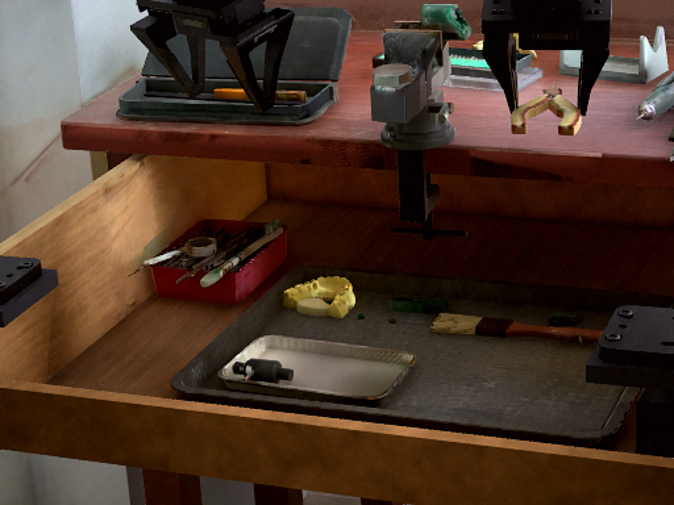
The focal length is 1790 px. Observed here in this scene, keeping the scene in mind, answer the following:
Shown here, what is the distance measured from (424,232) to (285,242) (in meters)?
0.19

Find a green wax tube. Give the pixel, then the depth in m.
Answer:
(442,21), 1.542 m

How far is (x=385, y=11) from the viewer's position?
1938 millimetres

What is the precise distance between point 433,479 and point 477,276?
1.401 feet

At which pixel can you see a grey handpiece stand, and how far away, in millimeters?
(631, 71), 1732 millimeters

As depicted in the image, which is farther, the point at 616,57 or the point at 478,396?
the point at 616,57

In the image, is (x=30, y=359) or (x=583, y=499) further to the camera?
(x=30, y=359)

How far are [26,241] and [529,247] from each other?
0.53m

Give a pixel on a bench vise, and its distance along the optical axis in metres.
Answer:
(420, 125), 1.551 metres

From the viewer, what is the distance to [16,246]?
1.49m

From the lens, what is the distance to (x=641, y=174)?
1.50 meters

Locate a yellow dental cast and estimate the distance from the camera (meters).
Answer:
(337,293), 1.645 meters

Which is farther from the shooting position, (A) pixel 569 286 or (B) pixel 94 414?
(A) pixel 569 286

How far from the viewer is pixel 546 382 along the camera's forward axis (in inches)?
58.25

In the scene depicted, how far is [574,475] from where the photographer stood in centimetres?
127.1

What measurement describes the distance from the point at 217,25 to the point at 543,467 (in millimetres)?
429

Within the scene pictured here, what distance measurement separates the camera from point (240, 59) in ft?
4.60

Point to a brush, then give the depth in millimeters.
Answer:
(515, 330), 1564 millimeters

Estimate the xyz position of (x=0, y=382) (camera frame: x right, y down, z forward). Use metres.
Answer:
(-0.271, 0.104, 1.444)

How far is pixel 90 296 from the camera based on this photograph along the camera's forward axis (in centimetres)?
160.8

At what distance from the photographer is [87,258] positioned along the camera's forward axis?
5.243 feet

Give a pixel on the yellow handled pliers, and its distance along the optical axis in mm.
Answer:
(519, 120), 1453 mm

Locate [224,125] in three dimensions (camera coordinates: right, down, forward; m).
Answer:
(-0.104, -0.117, 1.656)
